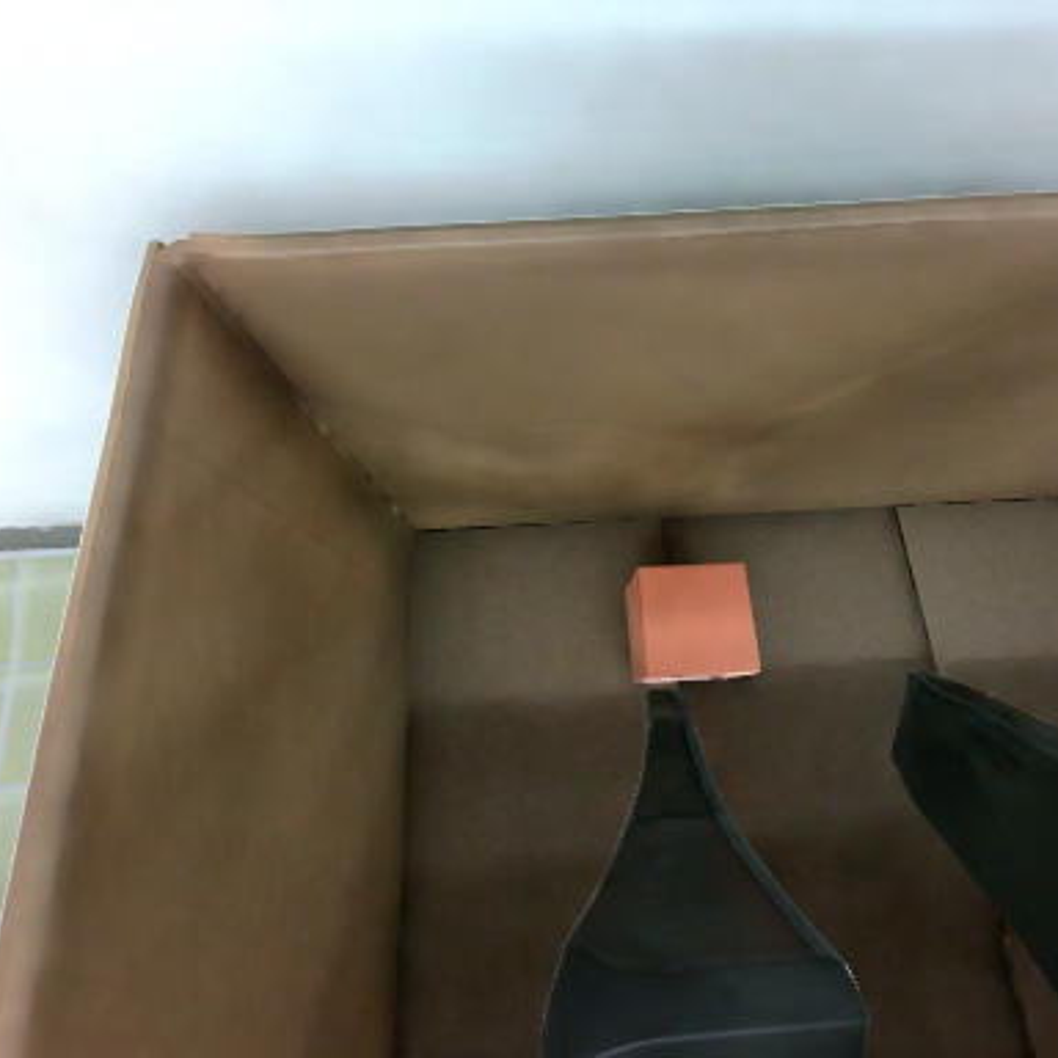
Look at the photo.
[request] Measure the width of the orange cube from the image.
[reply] Roughly 4.1cm.
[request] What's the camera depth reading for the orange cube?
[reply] Roughly 17.7cm.
